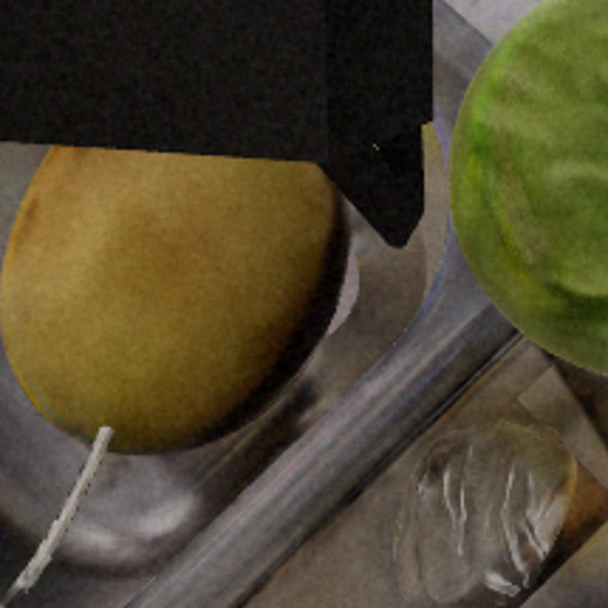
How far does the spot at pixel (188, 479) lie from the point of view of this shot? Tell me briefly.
Close to 63.3 cm.
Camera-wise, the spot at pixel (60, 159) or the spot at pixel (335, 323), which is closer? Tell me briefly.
The closer one is the spot at pixel (60, 159).
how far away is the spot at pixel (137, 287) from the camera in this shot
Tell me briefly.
I'd say 50.1 cm.
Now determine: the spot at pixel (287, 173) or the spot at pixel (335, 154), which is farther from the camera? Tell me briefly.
The spot at pixel (287, 173) is the more distant one.
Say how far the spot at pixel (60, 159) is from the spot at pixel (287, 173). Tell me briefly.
Close to 11.1 cm.
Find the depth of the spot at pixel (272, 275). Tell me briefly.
Approximately 51.6 cm.
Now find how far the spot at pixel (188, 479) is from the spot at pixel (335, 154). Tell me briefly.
It's about 55.2 cm.
